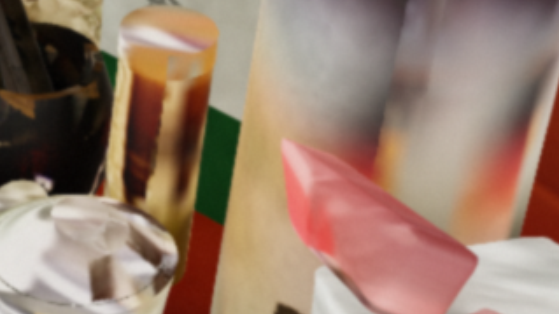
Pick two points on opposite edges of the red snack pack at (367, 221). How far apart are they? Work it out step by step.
Actual span ≈ 4.4 cm
Endpoints: (333, 272), (387, 193)
Span in pixels = √((387 - 333)² + (272 - 193)²) = 96 px
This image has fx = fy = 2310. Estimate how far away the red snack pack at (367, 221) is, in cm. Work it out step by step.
Depth = focal length × actual span / span in pixels = 2310 × 4.4 / 96 = 105.9 cm
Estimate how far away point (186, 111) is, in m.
1.157
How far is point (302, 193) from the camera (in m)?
1.055
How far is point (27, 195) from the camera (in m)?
1.145
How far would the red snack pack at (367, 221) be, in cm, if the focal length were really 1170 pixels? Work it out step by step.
Depth = focal length × actual span / span in pixels = 1170 × 4.4 / 96 = 53.6 cm
